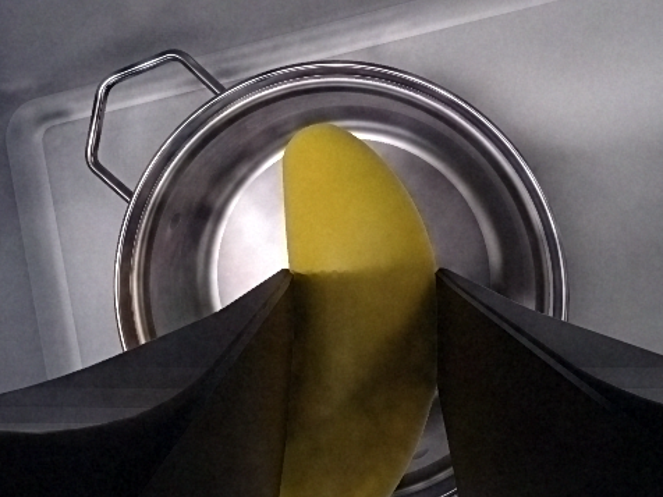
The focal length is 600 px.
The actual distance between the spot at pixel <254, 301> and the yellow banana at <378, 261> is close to 2.6 centimetres.
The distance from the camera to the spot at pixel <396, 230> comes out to 10.2 centimetres.
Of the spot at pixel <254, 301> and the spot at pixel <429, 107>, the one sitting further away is the spot at pixel <429, 107>.
